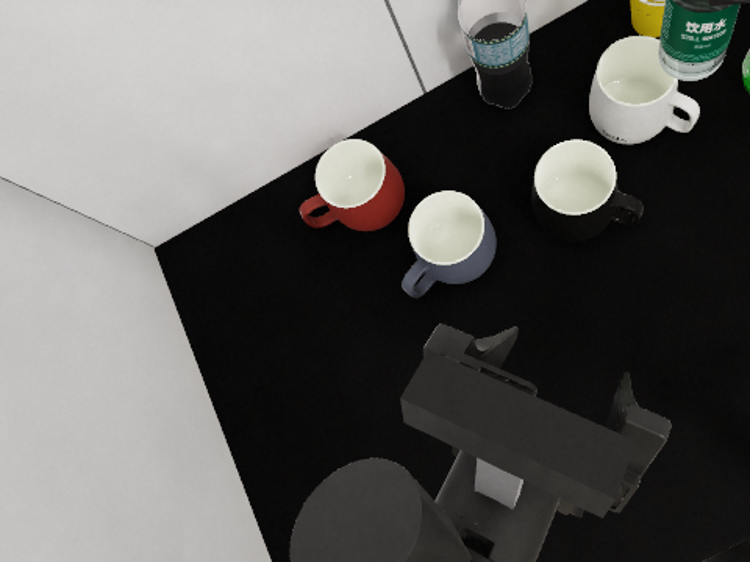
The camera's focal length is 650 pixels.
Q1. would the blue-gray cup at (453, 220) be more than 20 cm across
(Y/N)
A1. N

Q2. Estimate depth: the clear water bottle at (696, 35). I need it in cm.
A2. Approximately 53.4 cm

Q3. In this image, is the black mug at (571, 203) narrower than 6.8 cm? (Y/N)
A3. N

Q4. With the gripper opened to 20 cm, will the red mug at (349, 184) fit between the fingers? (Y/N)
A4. Y

